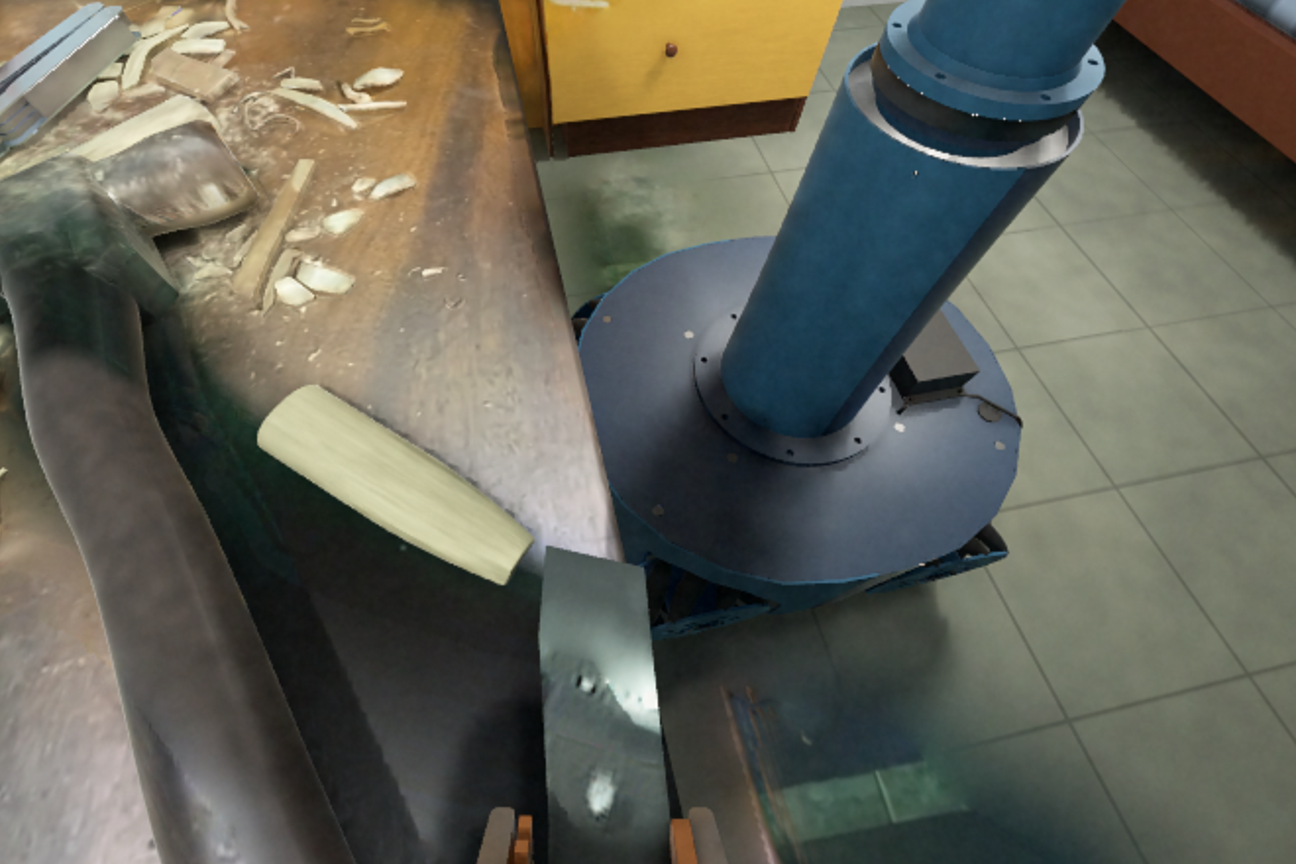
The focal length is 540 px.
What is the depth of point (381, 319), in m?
0.20
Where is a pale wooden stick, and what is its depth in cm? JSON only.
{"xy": [370, 472], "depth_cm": 16.0}
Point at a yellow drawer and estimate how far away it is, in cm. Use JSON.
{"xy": [786, 30], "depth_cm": 116.2}
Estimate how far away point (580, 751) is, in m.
0.10
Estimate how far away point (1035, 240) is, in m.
1.24
